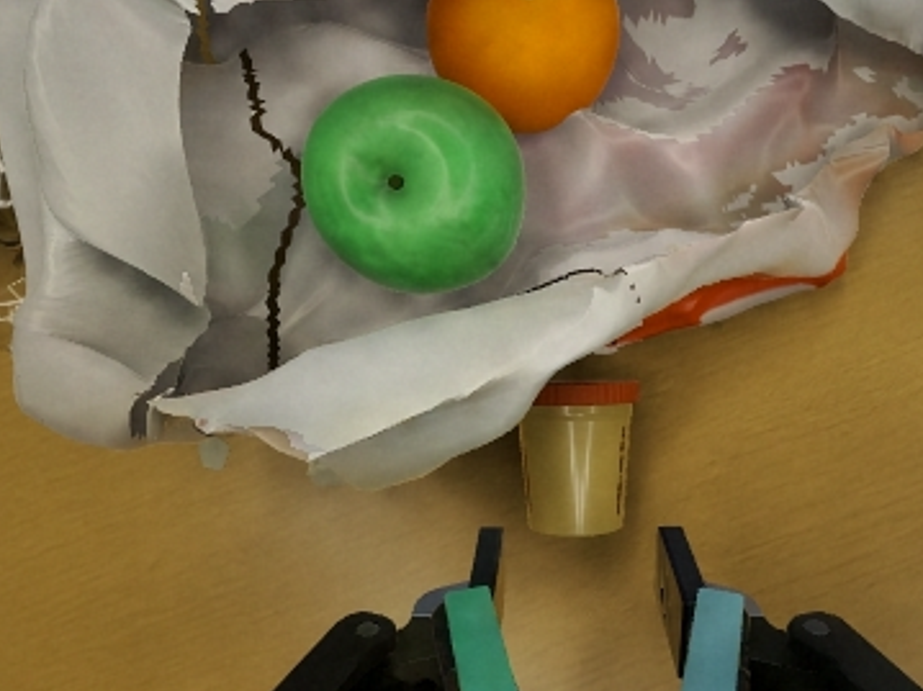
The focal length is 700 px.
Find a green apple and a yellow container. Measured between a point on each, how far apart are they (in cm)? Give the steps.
Green apple: pixel (451, 183), depth ≈ 22.9 cm
Yellow container: pixel (572, 443), depth ≈ 25.1 cm
Gap across the image ≈ 9.5 cm
Depth gap = 25.1 - 22.9 = 2.2 cm
Straight-line distance = sqrt(gap across the image^2 + depth gap^2) = sqrt(9.5^2 + 2.2^2) = 9.8 cm
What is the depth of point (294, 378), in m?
0.20
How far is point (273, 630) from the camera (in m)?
0.29
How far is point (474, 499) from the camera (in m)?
0.29
